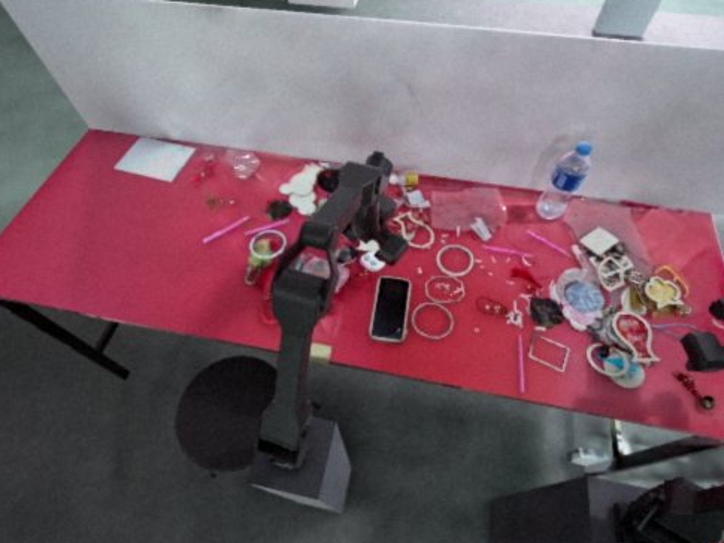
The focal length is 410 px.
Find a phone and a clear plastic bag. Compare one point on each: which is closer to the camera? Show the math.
Phone: pixel (391, 299), depth ≈ 94.5 cm
Clear plastic bag: pixel (479, 202), depth ≈ 109.4 cm
Comparison: 94.5 < 109.4
Closer: phone
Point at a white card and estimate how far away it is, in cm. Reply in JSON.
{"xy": [151, 163], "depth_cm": 121.2}
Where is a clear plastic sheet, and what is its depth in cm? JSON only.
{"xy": [617, 226], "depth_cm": 105.7}
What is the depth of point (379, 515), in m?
1.349
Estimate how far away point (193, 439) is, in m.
1.059
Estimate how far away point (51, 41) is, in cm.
105.2
